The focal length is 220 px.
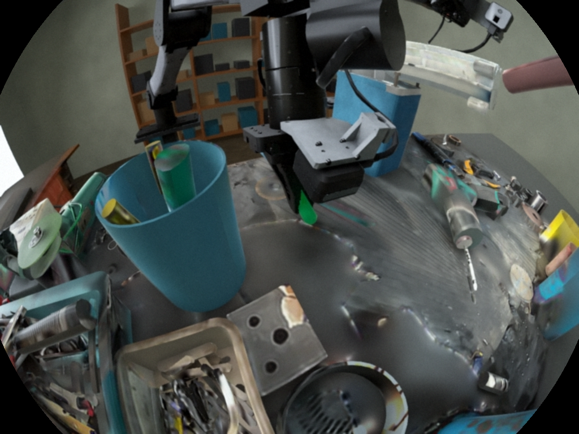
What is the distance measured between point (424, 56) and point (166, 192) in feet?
1.105

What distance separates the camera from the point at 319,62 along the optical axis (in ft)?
0.448

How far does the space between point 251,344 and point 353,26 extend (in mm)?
233

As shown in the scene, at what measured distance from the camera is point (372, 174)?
360mm

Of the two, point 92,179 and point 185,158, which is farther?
point 92,179

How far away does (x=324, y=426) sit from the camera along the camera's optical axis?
11.3 cm

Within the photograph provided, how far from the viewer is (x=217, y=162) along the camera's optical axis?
0.175m

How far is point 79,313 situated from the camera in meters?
0.095

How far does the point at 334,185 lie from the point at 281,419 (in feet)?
0.552

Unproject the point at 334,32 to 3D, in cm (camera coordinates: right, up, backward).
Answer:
(3.0, 12.3, -10.5)

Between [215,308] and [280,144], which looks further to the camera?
[215,308]

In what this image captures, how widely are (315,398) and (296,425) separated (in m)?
0.029

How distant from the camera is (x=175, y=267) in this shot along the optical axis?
134 millimetres

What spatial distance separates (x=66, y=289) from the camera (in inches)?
5.02

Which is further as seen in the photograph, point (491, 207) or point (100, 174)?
point (100, 174)

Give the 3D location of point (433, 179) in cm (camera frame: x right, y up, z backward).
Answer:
(25.3, 6.5, -31.9)

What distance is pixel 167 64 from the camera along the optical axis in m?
0.309
